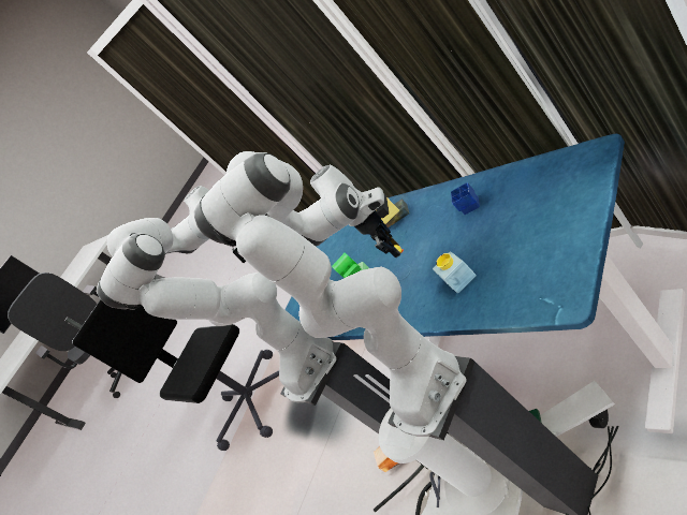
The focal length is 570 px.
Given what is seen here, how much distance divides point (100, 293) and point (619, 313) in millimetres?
1411

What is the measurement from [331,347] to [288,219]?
1.756ft

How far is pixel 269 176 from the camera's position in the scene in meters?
1.068

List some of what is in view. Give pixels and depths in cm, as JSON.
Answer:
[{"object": "blue square container", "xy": [469, 199], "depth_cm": 171.2}]

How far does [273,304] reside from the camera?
5.257 feet

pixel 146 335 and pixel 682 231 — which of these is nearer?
pixel 682 231

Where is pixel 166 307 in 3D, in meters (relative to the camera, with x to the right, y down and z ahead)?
(-0.436, 0.123, 1.409)

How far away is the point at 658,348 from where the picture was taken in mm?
1711

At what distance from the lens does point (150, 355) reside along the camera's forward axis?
3104mm

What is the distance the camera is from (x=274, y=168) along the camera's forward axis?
1.078m

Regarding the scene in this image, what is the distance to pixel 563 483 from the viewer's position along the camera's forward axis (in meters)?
1.618

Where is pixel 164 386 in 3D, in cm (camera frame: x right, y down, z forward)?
(-96.1, 69.5, 307.1)

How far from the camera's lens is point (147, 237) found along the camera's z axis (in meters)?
1.397

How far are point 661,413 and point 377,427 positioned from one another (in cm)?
87.5

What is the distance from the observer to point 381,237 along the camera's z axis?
161.1cm

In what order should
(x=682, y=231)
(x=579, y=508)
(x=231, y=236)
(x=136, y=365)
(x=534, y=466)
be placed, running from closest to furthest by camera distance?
1. (x=231, y=236)
2. (x=534, y=466)
3. (x=579, y=508)
4. (x=682, y=231)
5. (x=136, y=365)

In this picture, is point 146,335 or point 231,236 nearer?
point 231,236

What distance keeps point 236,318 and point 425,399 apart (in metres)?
0.601
